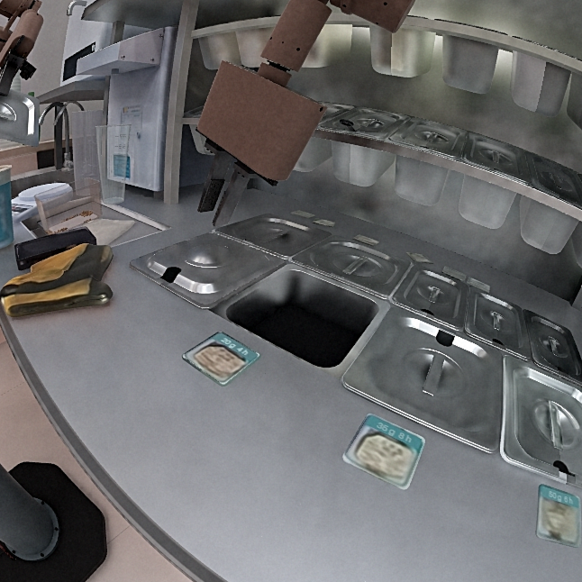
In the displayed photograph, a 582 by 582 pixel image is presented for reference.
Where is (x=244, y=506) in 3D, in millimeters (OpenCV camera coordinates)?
(-28, 132, 162)

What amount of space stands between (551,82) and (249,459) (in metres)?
0.552

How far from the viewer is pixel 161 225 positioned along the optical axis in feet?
1.814

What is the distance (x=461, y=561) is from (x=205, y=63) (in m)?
0.840

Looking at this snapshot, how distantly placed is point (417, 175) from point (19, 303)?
1.796 feet

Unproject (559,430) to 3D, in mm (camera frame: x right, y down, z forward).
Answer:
(283, 148, 229)

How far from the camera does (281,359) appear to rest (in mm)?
287

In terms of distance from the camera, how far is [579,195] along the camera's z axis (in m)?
0.316

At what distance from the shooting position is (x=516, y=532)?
0.140 m

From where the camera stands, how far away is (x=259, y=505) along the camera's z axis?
0.539ft

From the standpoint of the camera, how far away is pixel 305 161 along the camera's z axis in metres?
0.528

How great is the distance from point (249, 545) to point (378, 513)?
8.4cm

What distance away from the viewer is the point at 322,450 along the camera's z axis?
207 millimetres

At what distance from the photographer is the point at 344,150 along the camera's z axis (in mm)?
465

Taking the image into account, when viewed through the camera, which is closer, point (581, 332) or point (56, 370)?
point (56, 370)

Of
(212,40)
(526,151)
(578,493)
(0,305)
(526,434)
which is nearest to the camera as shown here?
(578,493)

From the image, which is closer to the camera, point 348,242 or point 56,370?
point 56,370
